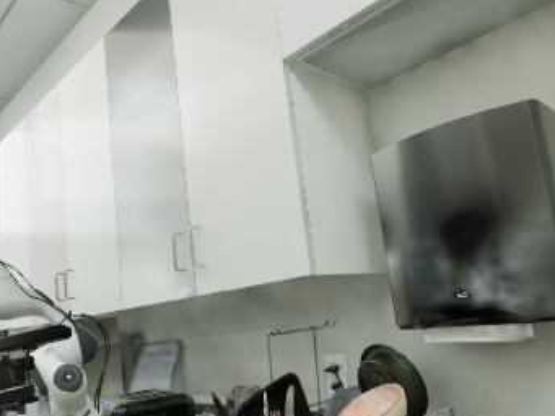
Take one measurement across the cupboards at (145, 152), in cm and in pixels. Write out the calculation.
True span ≈ 95.5 cm
Edges: (132, 6), (160, 303)
Apparent span = √((160 − 132)² + (303 − 6)²) = 298 px
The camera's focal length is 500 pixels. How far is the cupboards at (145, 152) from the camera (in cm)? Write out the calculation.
Distance from the camera = focal length × true span / apparent span = 500 × 95.5 / 298 = 160.2 cm
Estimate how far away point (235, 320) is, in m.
1.68
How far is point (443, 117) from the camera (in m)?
1.17
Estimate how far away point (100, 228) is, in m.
1.72
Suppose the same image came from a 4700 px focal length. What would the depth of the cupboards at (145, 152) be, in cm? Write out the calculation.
Distance from the camera = focal length × true span / apparent span = 4700 × 95.5 / 298 = 1506.2 cm
